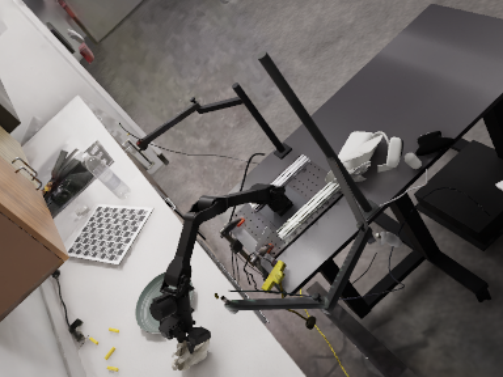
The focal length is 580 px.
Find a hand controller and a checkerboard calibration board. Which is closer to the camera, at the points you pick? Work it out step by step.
Hand controller: pixel (396, 153), depth ≈ 180.9 cm
Checkerboard calibration board: pixel (119, 232), depth ≈ 251.8 cm
Comparison: 180.9 < 251.8
Closer to the camera: hand controller
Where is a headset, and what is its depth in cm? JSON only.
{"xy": [363, 145], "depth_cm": 193.6}
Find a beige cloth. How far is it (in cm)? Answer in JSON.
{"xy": [184, 364], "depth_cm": 181.9}
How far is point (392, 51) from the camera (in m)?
2.271
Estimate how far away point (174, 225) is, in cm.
234.9
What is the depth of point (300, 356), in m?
2.649
